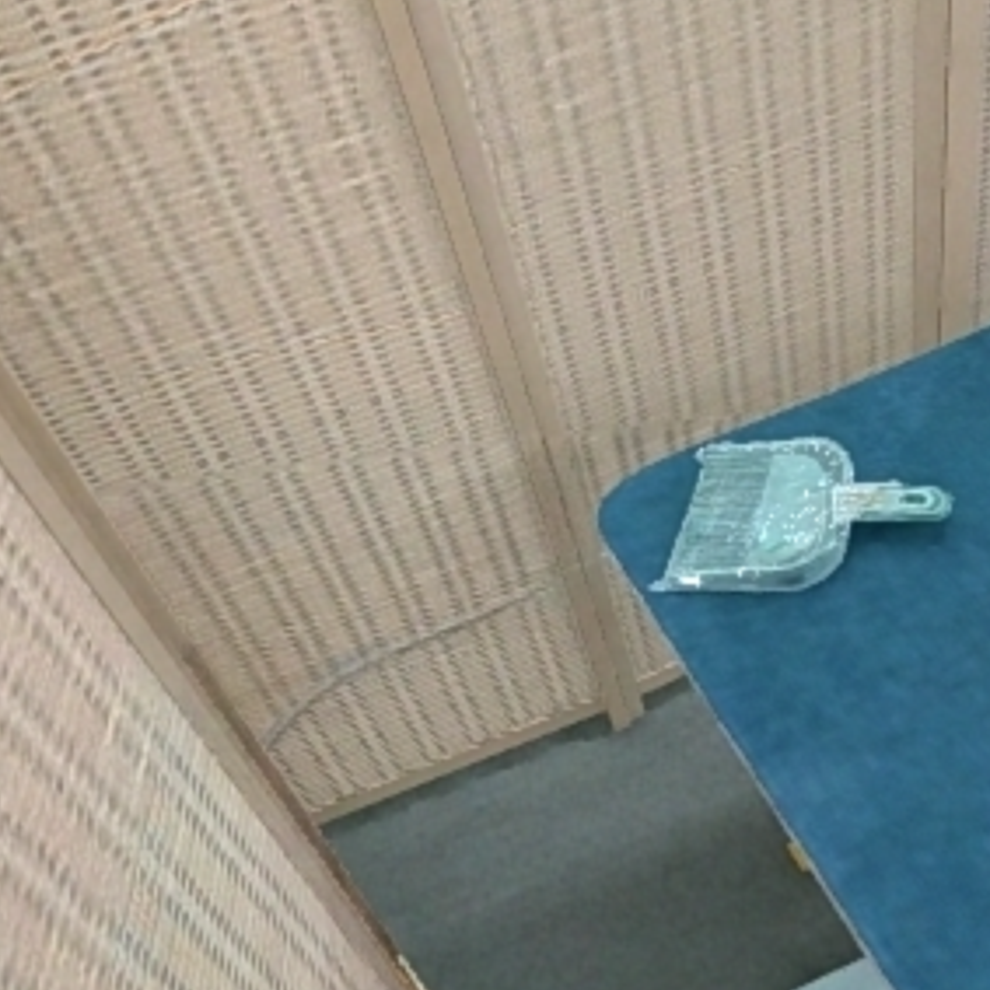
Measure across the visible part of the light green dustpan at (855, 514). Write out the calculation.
Physical size: about 19.9 cm
Opposite edges: (685, 514), (948, 514)
Size in pixels = 948 - 685 = 263 px
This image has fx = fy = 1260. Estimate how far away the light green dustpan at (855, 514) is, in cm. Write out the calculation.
Distance = focal length * physical size / size in pixels = 1260 * 19.9 / 263 = 95.3 cm
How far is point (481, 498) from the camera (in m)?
1.442
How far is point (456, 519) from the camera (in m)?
1.451
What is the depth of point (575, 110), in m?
1.169
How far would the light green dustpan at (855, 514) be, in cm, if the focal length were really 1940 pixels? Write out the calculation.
Distance = focal length * physical size / size in pixels = 1940 * 19.9 / 263 = 146.8 cm
